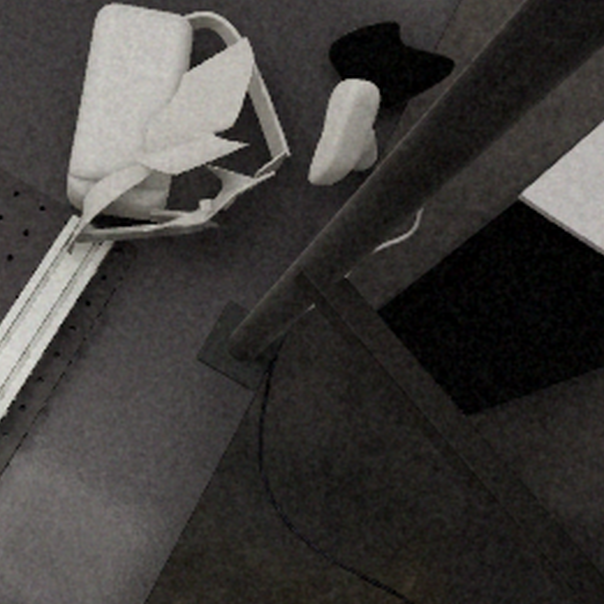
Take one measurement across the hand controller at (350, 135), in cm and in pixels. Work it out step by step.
True size ≈ 9.0 cm
Edges: (337, 182), (366, 81)
Size in the image = sqrt((366 - 337)^2 + (182 - 81)^2) = 105 px
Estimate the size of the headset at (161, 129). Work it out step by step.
True size ≈ 18.3 cm
Edges: (76, 129), (282, 129)
Size in the image = 282 - 76 = 206 px
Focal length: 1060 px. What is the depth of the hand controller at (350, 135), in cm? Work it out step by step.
Depth = focal length * true size / size in the image = 1060 * 9.0 / 105 = 90.9 cm
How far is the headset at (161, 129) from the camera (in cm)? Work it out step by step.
Depth = focal length * true size / size in the image = 1060 * 18.3 / 206 = 94.2 cm
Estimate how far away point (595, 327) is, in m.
1.262
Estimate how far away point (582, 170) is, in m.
1.123
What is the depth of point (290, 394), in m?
1.759
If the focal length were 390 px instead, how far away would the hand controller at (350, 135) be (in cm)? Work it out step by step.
Depth = focal length * true size / size in the image = 390 * 9.0 / 105 = 33.4 cm
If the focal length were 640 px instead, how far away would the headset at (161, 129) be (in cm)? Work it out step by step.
Depth = focal length * true size / size in the image = 640 * 18.3 / 206 = 56.9 cm
